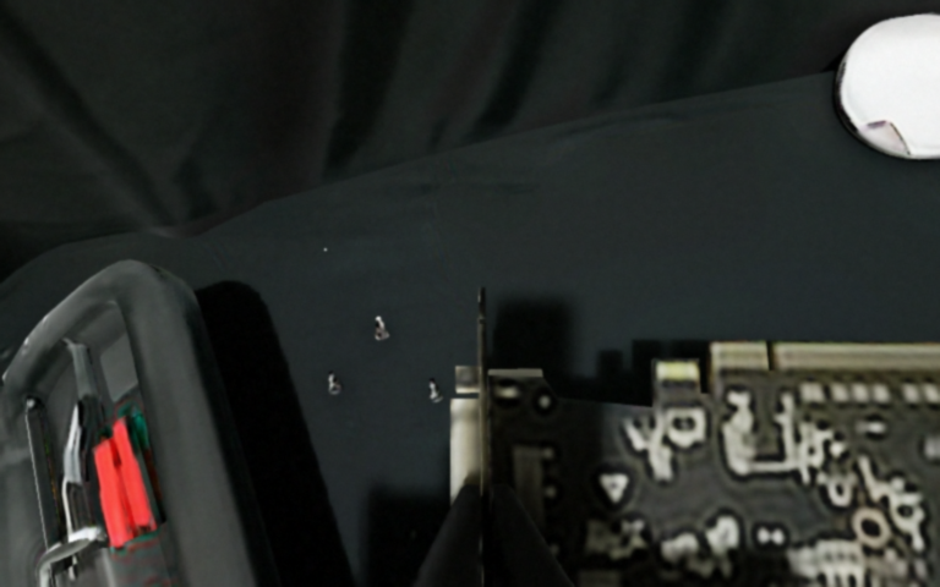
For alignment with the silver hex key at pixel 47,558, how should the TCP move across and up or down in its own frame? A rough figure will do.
Go 14 cm left and 8 cm down.
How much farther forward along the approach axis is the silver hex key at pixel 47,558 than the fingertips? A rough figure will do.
Around 6 cm forward.
